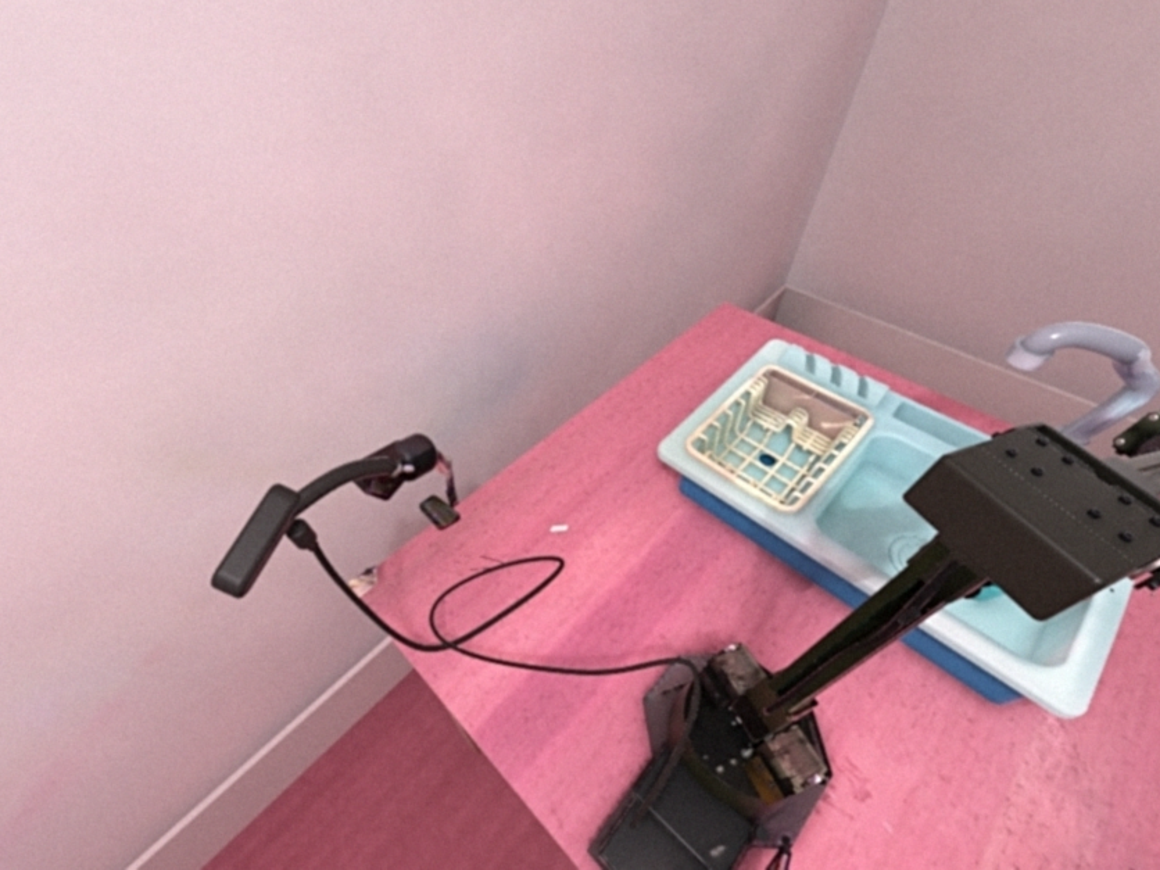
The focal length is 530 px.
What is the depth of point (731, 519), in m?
0.64
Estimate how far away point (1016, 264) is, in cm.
138.4
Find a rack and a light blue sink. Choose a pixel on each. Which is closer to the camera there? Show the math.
Rack: pixel (790, 400), depth ≈ 68.9 cm
Light blue sink: pixel (866, 550), depth ≈ 60.1 cm
Comparison: 60.1 < 68.9
Answer: light blue sink
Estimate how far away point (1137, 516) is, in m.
0.23
